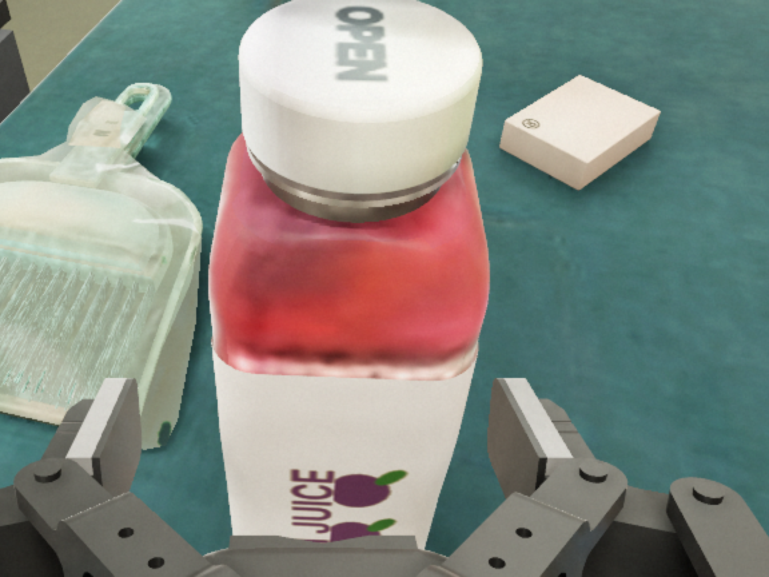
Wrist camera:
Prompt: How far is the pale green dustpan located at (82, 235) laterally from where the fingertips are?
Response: left: 9.9 cm

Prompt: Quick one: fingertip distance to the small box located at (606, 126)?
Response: 30.4 cm

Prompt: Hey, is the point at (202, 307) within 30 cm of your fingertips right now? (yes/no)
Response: yes

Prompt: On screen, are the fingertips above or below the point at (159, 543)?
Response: above

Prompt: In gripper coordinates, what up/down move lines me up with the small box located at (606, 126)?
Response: up: 2.9 cm

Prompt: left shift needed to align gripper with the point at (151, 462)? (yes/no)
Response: yes

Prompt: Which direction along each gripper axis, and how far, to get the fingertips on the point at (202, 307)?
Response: left: 4.7 cm, then down: 3.8 cm, then forward: 15.8 cm

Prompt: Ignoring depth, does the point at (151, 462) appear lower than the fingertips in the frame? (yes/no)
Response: yes

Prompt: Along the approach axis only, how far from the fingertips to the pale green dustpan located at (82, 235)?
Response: 15.6 cm

